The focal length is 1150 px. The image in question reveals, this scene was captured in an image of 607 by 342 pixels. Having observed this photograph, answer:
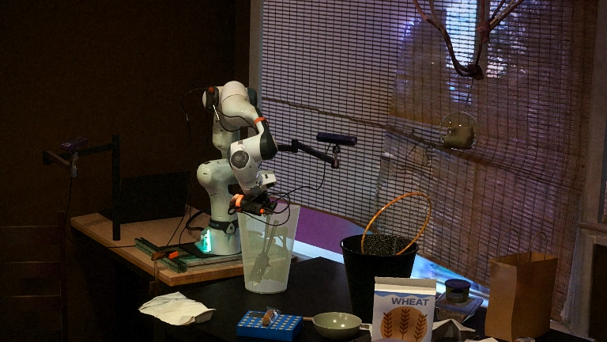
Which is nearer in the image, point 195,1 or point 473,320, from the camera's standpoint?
point 473,320

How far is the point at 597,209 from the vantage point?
4480 mm

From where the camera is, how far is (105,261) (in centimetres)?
554.7

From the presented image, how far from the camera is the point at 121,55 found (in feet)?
17.738

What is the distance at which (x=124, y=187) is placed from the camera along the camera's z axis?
5185 mm

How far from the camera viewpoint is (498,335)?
3912 millimetres

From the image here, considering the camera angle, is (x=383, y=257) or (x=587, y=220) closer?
(x=383, y=257)

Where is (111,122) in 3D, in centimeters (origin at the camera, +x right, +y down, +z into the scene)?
(-90.6, -23.0, 543.4)

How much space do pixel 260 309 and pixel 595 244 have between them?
1.371 metres

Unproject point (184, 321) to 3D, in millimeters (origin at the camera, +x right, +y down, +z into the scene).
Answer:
(-409, 515, 3951)

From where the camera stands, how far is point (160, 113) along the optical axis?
5628mm

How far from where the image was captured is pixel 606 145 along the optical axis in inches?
174.61

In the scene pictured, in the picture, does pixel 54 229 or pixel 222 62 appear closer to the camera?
pixel 54 229

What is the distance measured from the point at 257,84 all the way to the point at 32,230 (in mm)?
1836

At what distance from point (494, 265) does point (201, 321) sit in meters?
1.025

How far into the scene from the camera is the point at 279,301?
4.238 metres

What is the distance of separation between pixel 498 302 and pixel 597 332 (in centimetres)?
87.8

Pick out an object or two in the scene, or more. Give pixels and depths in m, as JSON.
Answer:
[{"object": "green bowl", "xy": [340, 322], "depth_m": 3.942}, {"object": "blue polka dot box", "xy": [250, 328], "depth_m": 3.852}, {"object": "brown paper bag", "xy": [524, 296], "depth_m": 3.868}, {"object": "dark chair", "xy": [43, 303], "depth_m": 4.277}]
